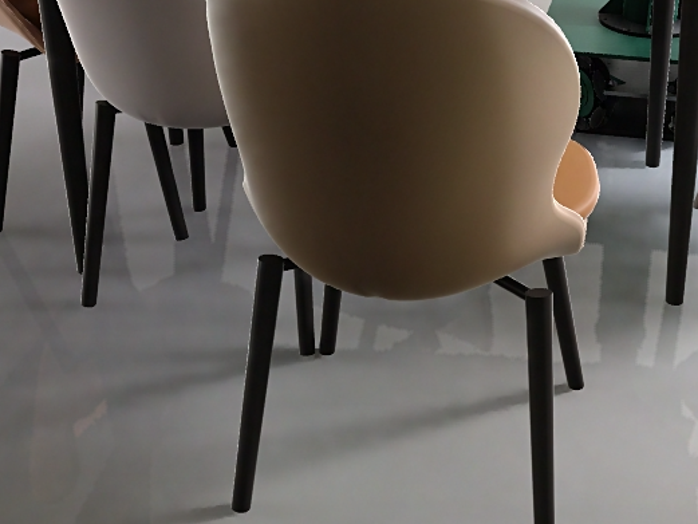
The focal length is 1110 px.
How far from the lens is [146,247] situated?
225.9 cm

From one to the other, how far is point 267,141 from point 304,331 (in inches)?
29.06

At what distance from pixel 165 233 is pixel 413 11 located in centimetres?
135.6

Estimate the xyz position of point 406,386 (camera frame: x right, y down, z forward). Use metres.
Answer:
(0.096, 0.204, 1.843)

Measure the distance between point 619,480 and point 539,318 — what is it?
382 millimetres

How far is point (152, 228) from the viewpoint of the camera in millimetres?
2321

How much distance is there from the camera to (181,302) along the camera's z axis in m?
2.09

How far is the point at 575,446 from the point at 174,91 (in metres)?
0.81

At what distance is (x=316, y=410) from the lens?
1804mm

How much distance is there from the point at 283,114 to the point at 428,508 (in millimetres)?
697

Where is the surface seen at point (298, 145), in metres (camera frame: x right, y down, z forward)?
(-0.053, -0.123, 1.181)

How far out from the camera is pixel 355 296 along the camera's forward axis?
207.5 centimetres

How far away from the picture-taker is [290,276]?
84.40 inches

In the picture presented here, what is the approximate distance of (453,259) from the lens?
49.37 inches

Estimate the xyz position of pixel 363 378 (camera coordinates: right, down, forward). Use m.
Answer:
(0.026, 0.192, 1.867)

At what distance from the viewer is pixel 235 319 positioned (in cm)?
203.1

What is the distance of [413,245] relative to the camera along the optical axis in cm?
123.6

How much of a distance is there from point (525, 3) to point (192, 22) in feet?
2.20
